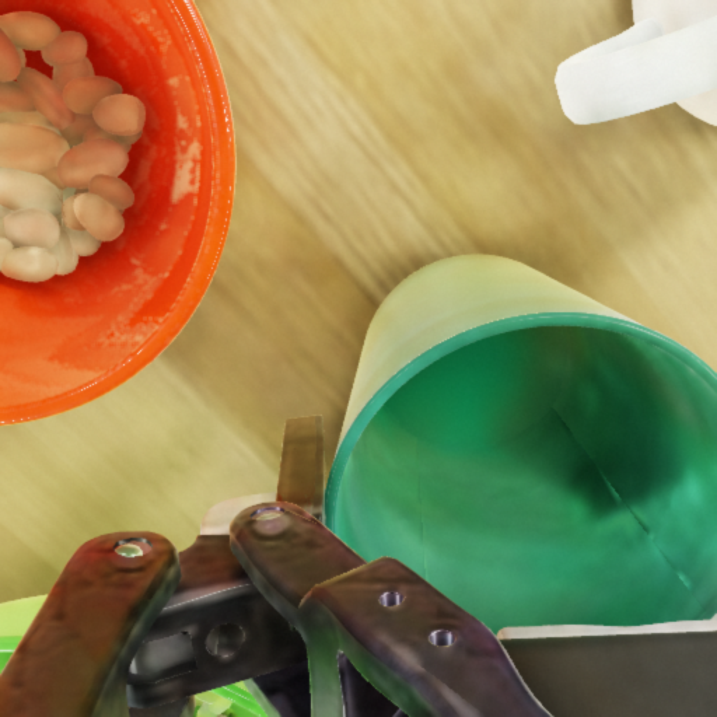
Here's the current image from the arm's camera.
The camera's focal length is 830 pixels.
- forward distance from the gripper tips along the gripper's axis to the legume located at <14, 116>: 4.4 centimeters
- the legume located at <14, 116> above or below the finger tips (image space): above
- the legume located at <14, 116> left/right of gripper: left
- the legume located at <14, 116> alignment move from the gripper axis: left 10.9 centimeters; up 6.1 centimeters
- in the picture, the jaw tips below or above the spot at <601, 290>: below
